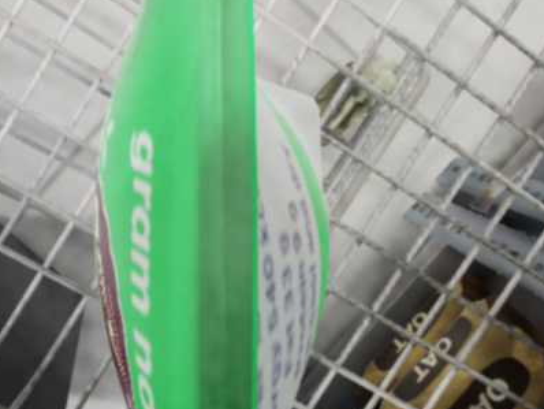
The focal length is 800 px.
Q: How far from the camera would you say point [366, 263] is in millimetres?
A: Close to 924 mm.
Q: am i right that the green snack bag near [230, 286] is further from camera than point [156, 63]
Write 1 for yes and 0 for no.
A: 0
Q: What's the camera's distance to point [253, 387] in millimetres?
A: I'd say 95 mm.
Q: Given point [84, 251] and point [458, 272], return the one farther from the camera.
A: Point [84, 251], it's more distant.
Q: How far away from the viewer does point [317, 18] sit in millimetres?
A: Somewhere near 864 mm.
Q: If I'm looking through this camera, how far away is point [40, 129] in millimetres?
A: Close to 833 mm.
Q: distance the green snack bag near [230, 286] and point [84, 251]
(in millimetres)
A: They're about 782 mm apart.
